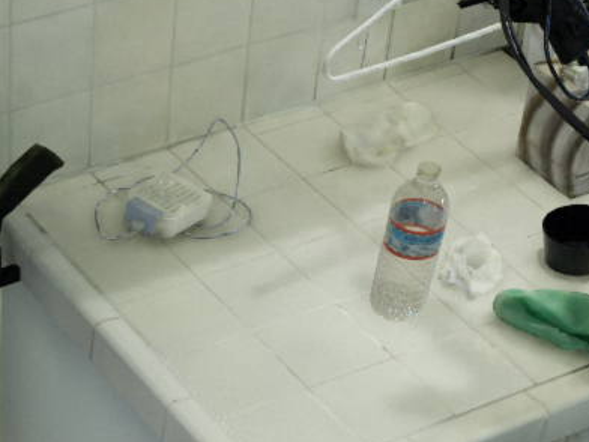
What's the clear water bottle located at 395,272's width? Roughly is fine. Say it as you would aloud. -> six centimetres
